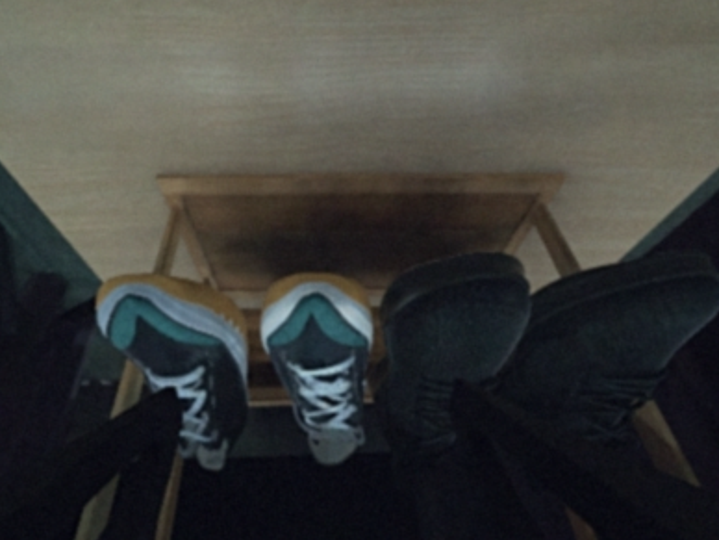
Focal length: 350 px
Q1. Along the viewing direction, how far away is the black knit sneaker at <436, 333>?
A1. 21.8 cm

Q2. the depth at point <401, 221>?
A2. 47.3 cm

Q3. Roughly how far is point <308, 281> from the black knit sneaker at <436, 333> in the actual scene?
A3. 8.5 cm

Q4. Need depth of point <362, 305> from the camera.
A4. 22.1 cm

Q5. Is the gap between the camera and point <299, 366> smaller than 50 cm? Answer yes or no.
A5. Yes

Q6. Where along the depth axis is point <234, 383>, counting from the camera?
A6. 27.5 cm

